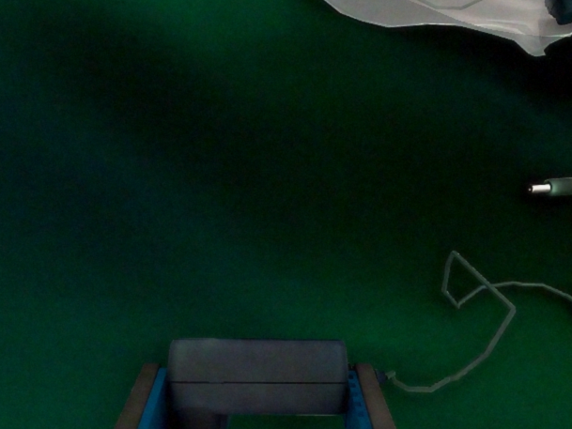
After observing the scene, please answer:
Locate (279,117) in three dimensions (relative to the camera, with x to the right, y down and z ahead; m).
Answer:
(-0.005, -0.060, 0.257)

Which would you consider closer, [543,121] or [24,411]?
[24,411]

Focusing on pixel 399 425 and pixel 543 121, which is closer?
pixel 399 425

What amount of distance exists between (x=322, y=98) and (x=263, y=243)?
0.107 metres

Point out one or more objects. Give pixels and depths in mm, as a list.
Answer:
- power adapter [258, 372]: 133 mm

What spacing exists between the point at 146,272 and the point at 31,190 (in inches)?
3.43

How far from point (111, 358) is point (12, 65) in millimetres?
208

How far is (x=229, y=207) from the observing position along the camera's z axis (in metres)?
0.228

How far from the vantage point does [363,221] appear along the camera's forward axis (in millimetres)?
229

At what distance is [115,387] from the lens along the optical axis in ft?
0.606

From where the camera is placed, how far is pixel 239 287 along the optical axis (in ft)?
0.685

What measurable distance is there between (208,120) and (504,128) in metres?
0.183

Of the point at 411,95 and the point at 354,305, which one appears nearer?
the point at 354,305

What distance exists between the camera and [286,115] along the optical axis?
258 millimetres

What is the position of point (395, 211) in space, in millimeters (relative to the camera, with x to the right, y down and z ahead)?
(61, -1, 232)

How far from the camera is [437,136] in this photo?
256 millimetres

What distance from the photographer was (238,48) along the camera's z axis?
0.920 ft

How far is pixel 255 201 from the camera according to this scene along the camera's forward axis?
0.758 ft
